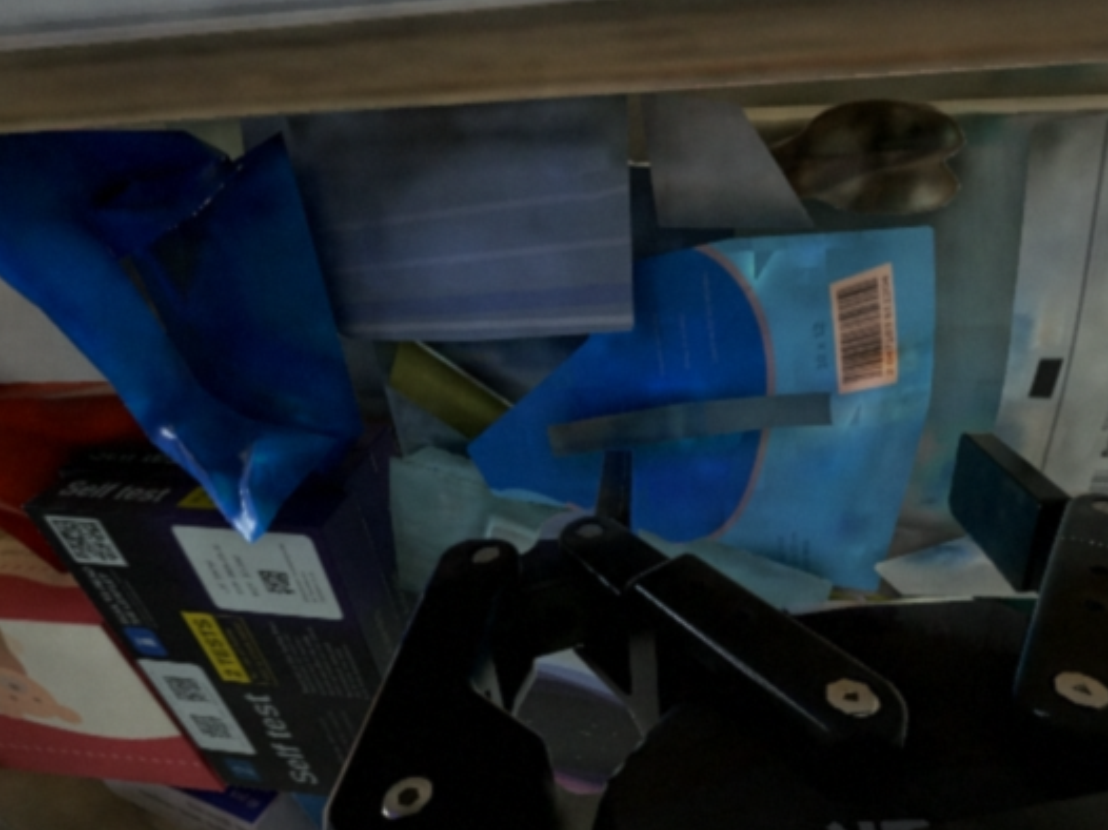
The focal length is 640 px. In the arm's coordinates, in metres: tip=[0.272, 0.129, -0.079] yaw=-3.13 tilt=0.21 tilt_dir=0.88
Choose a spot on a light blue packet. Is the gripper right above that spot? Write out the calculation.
Light blue packet: pixel (755, 413)
Going straight down, the gripper lands at: (783, 443)
Error right in the picture ≈ -0.009 m
Error up in the picture ≈ 0.010 m
Picture right, in the arm's axes = (cos(yaw), sin(yaw)) = (cos(-3.13), sin(-3.13)) = (-1.000, -0.012)
Picture up, in the arm's axes = (-sin(yaw), cos(yaw)) = (0.012, -1.000)
Move = error right * picture right + error up * picture up = -0.009 * (-1.000, -0.012) + 0.010 * (0.012, -1.000) = (0.009, -0.010) m
New position = tip + move = (0.272, 0.129) + (0.009, -0.010) = (0.281, 0.119) m
Length of the move = sqrt(0.009^2 + (-0.010)^2) = 0.013 m
Lined up (within 0.02 m)? 0.013 < 0.02, so yes
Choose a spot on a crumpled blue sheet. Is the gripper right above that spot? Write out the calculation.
Crumpled blue sheet: pixel (258, 392)
Going straight down, the gripper lands at: (783, 443)
Error right in the picture ≈ -0.173 m
Error up in the picture ≈ 0.001 m
Picture right, in the arm's axes = (cos(yaw), sin(yaw)) = (cos(-3.13), sin(-3.13)) = (-1.000, -0.012)
Picture up, in the arm's axes = (-sin(yaw), cos(yaw)) = (0.012, -1.000)
Move = error right * picture right + error up * picture up = -0.173 * (-1.000, -0.012) + 0.001 * (0.012, -1.000) = (0.173, 0.001) m
New position = tip + move = (0.272, 0.129) + (0.173, 0.001) = (0.445, 0.130) m
Length of the move = sqrt(0.173^2 + 0.001^2) = 0.173 m
Lined up (within 0.02 m)? 0.173 >= 0.02, so no
